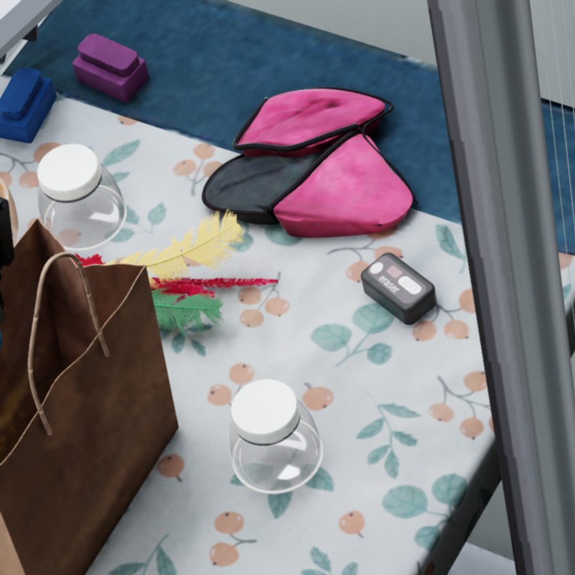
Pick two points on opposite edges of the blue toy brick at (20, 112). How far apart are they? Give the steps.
Real size ≈ 6.7 cm
Edges: (6, 138), (41, 74)
Size in pixels = √((41 − 6)² + (138 − 74)²) = 73 px
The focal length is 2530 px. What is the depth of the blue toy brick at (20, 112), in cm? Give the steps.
Distance from the camera = focal length × real size / size in pixels = 2530 × 6.7 / 73 = 232.2 cm
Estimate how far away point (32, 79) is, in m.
2.294
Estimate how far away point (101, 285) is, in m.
1.935
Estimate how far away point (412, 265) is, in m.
2.148
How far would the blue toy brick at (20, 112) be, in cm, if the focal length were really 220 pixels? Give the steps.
Distance from the camera = focal length × real size / size in pixels = 220 × 6.7 / 73 = 20.2 cm
